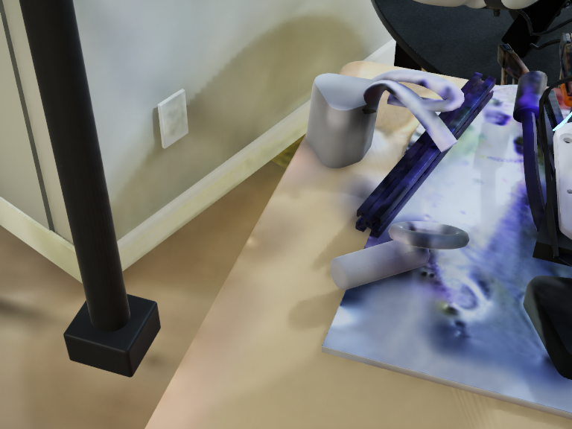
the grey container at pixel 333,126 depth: 1.01 m.
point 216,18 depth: 2.07 m.
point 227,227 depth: 2.31 m.
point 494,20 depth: 1.56 m.
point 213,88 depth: 2.17 m.
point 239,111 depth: 2.29 m.
